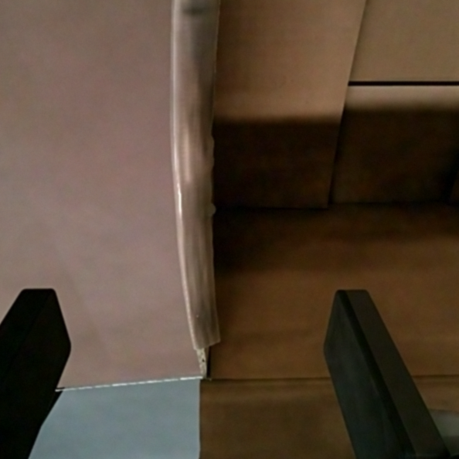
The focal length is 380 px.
What is the forward (approach-axis) distance from the jaw tips to the spot at (243, 58)?
=> 9.6 inches.
Which direction and how far sideways to align the fingertips with the spot at (243, 58)?
=> Right 1.1 inches.
Lateral offset direction of the spot at (280, 317) relative to the TCP: left or right?
=> Right.
